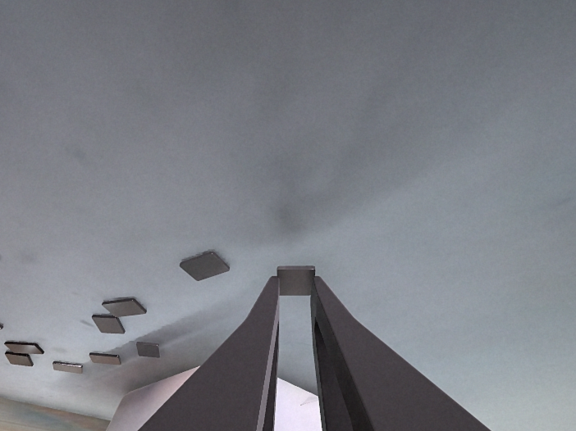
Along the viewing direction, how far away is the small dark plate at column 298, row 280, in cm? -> around 11.1 centimeters
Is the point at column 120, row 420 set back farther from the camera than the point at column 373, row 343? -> yes
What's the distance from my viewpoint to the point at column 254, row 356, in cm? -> around 6.3 centimeters
